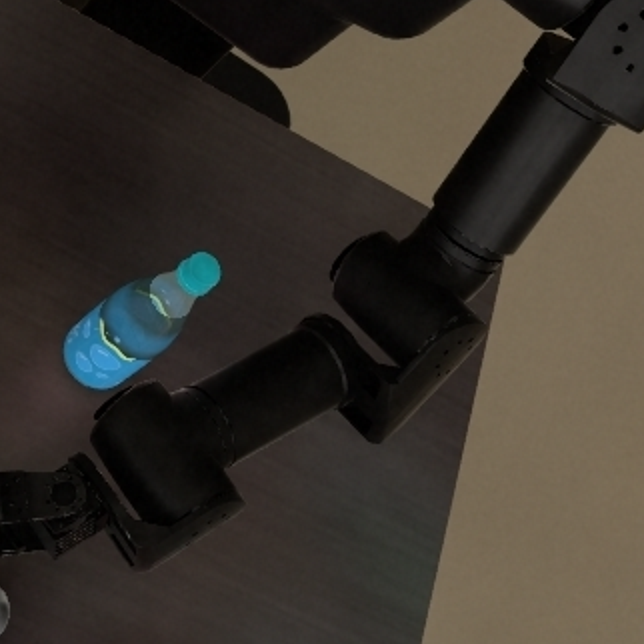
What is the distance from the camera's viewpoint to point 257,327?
172.9 centimetres

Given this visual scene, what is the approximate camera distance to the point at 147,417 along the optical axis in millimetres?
1361

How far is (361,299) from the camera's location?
57.97 inches

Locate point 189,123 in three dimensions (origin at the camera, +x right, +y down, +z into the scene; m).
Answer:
(-0.135, -0.203, 1.772)

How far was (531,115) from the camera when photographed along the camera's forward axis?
1.420 meters

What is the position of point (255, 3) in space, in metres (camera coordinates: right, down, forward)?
(-0.057, -0.271, 1.487)

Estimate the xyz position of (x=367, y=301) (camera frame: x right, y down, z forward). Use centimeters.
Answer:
(3.7, -1.7, 146.9)

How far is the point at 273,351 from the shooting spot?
4.735ft

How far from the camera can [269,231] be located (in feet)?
5.832

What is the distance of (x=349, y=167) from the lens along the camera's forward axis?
1862mm

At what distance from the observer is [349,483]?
5.648 feet

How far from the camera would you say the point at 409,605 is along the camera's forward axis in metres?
1.709
